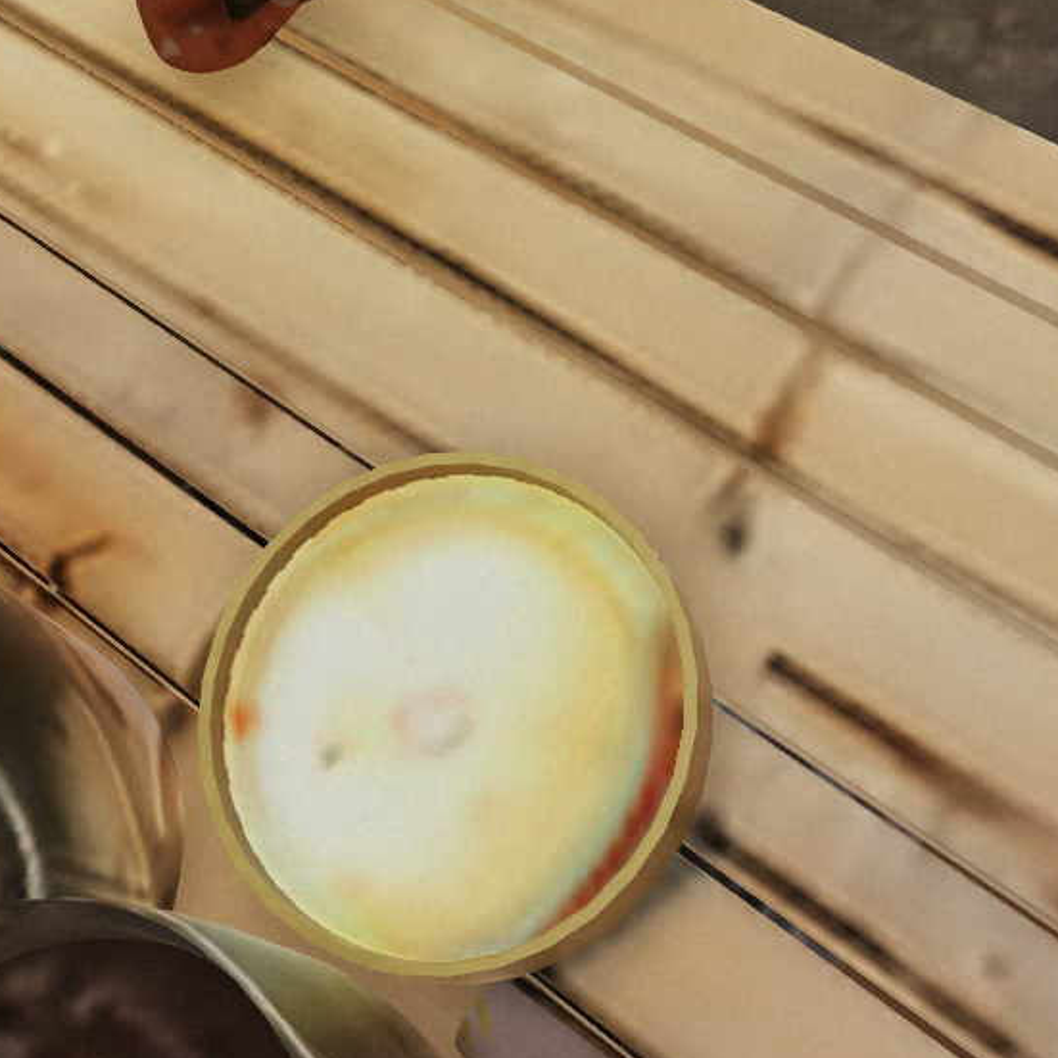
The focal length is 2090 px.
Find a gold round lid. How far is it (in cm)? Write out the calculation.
Position in the image: (438, 659)
Edge pixels: (268, 908), (641, 535)
Apparent span = √((641 - 268)² + (908 - 535)²) = 528 px
Physical span ≈ 8.1 cm
Distance = focal length × physical span / apparent span = 2090 × 8.1 / 528 = 32.1 cm
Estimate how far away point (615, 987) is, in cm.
30.9
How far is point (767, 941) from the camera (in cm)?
30.4
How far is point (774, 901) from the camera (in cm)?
30.6
